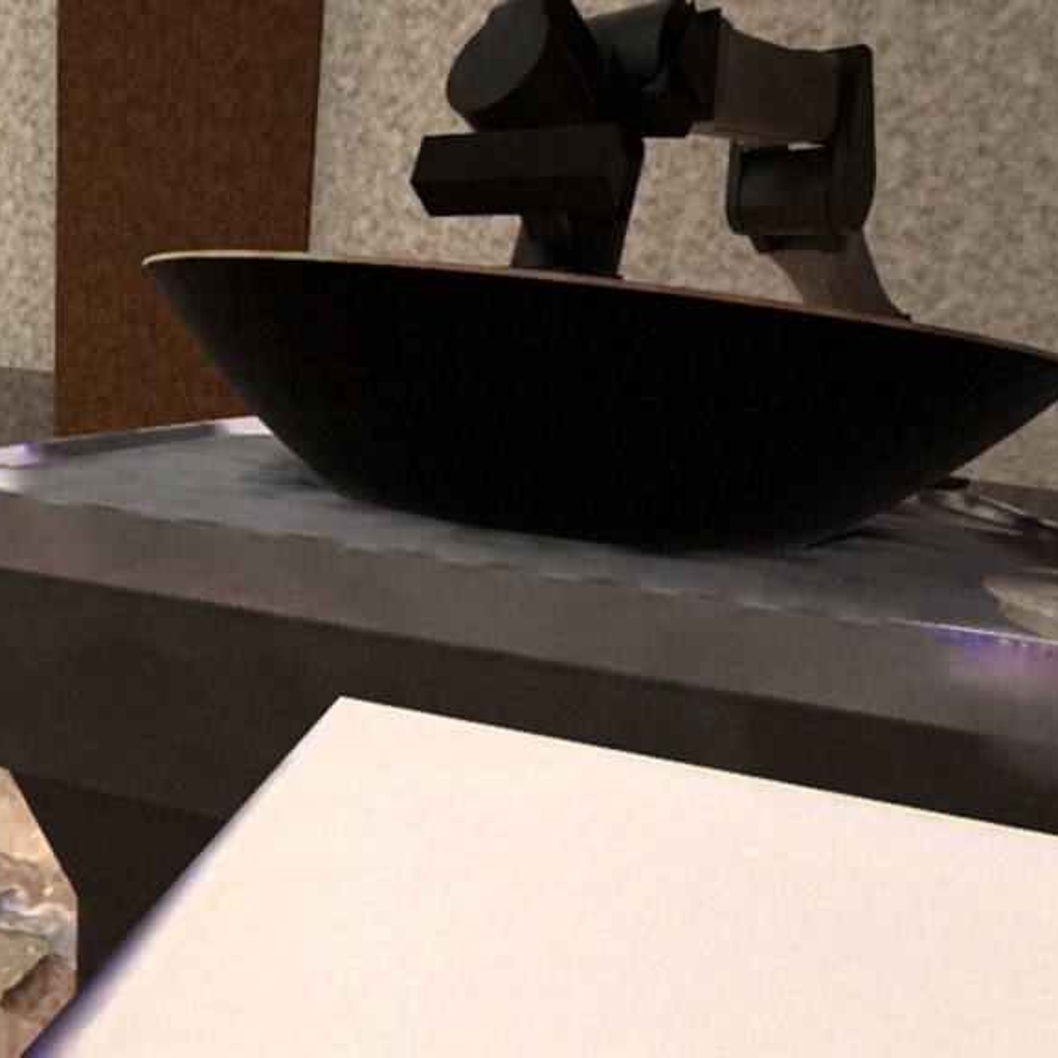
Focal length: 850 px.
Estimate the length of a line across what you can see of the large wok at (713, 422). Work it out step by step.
Actual size ≈ 36.0 cm
Endpoints: (215, 367), (984, 453)
Size in pixels = √((984 - 215)² + (453 - 367)²) = 774 px
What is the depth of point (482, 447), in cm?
35.7
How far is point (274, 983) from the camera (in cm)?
7.9
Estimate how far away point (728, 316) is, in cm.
28.6
